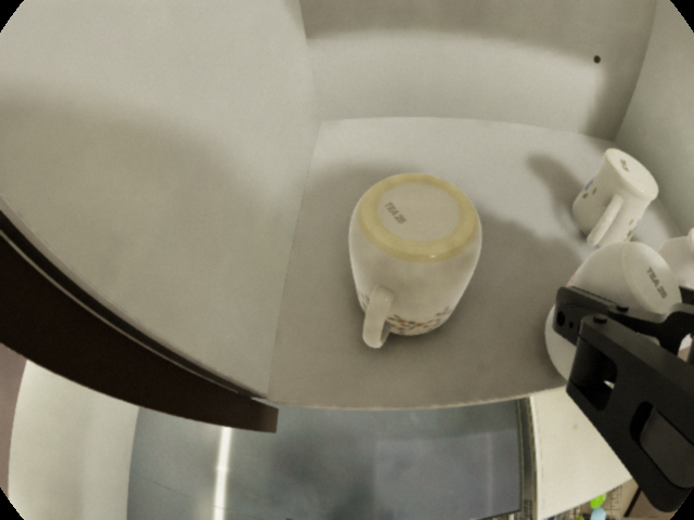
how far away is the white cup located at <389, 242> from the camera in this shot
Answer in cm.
10.6 cm
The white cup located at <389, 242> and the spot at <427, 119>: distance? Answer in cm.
25.3 cm
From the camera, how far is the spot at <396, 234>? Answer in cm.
11.0 cm
